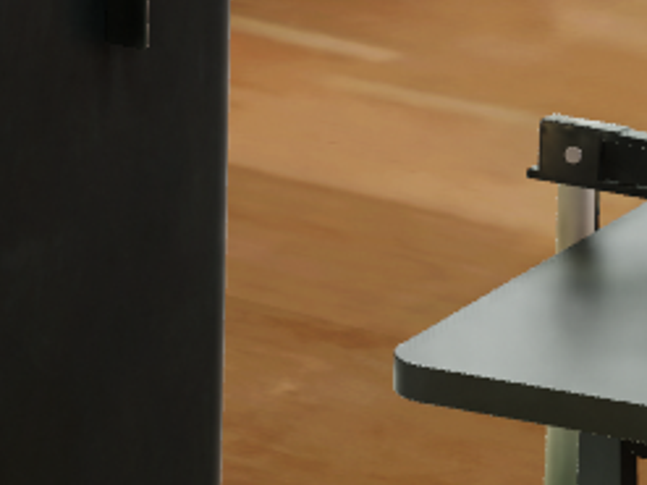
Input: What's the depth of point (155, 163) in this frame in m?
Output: 2.82
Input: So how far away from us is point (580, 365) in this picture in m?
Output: 2.22
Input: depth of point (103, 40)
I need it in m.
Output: 2.77
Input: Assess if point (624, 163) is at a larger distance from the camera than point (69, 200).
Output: No.
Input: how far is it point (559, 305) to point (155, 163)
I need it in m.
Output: 0.56
